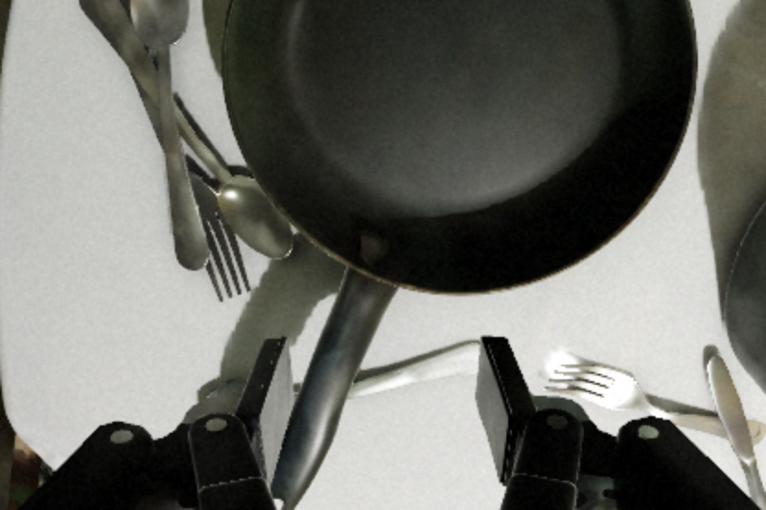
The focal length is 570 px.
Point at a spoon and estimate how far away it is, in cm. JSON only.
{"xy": [150, 13], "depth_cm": 24.4}
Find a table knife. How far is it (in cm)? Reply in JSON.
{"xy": [739, 429], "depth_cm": 32.6}
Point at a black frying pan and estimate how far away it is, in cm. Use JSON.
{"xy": [479, 76], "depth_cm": 25.4}
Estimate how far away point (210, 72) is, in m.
0.26
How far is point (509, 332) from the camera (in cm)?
30.7
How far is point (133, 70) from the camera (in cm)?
24.9
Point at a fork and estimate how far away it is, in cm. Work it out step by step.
Pixel: (205, 203)
Edge pixels: (201, 178), (239, 294)
Size in pixels = sqrt((239 - 201)^2 + (294 - 178)^2) = 122 px
Physical size: about 6.2 cm
Depth = focal length * physical size / size in pixels = 570 * 6.2 / 122 = 29.0 cm
